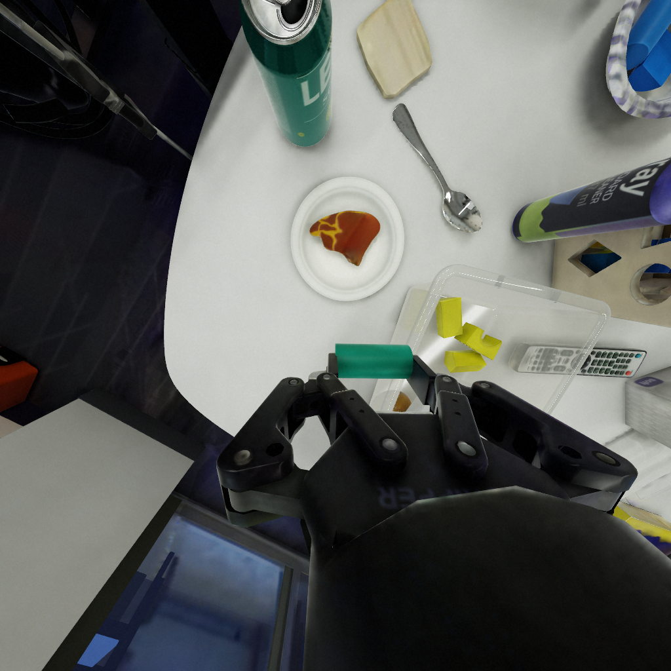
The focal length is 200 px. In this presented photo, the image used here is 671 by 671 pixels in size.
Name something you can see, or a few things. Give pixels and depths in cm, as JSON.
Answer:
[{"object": "beige slab", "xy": [402, 49], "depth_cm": 22.2}, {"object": "purple spray bottle", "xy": [620, 198], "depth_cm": 17.6}, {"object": "green soda can", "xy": [291, 79], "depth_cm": 15.9}, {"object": "green cylinder", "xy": [359, 362], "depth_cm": 15.3}, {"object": "toy steak", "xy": [355, 239], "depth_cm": 27.5}, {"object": "yellow arch", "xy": [472, 342], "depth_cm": 30.6}]

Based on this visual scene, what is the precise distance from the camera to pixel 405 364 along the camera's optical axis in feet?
0.51

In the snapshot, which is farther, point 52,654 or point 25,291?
point 25,291

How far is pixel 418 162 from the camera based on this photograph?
26.1 centimetres

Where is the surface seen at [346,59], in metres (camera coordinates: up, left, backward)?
(0.311, -0.013, -0.230)

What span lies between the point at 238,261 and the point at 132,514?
138.5 cm

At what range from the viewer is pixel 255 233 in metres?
0.28

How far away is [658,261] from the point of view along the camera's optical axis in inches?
8.02

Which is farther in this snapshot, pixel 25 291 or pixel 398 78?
pixel 25 291

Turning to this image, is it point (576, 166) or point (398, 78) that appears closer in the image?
point (398, 78)

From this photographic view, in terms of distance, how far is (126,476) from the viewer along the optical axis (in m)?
1.02

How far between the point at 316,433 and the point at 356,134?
1.528ft

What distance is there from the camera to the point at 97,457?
39.41 inches

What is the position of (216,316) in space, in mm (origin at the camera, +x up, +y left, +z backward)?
(29, 187, -322)

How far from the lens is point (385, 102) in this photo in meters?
0.24

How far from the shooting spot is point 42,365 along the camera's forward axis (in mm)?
1164

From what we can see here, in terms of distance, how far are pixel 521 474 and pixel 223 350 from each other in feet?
1.21

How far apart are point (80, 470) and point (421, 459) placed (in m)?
1.59
